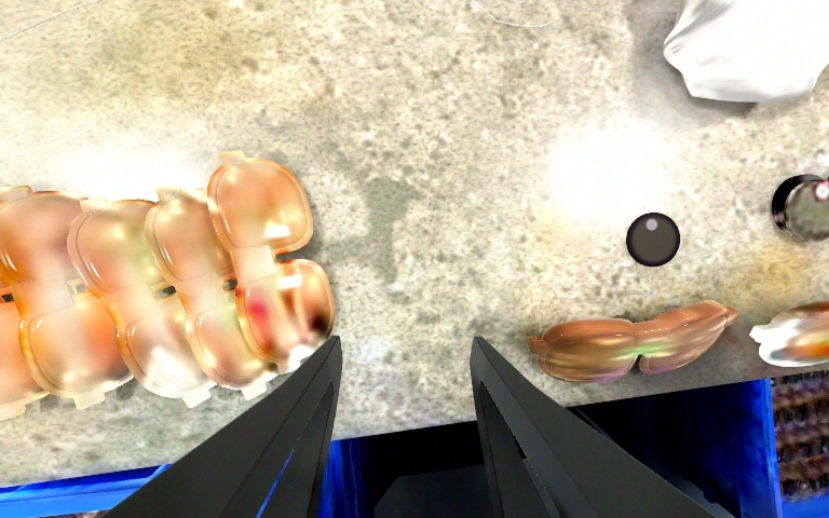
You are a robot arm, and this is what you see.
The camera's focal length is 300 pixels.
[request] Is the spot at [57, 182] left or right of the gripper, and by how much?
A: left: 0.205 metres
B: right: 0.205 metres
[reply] A
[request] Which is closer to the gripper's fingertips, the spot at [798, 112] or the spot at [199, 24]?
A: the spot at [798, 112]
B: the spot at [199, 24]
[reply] B
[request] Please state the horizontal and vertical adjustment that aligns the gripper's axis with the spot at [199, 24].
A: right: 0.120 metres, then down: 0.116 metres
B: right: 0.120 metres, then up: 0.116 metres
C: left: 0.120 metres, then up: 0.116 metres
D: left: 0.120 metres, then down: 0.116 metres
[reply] C
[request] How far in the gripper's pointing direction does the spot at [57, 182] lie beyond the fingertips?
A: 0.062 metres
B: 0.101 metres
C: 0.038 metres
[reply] B
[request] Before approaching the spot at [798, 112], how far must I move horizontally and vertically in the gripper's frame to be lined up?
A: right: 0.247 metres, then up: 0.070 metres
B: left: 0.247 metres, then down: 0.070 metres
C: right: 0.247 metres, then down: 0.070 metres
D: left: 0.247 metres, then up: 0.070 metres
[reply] A
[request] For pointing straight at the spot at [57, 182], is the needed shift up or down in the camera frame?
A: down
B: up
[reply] B
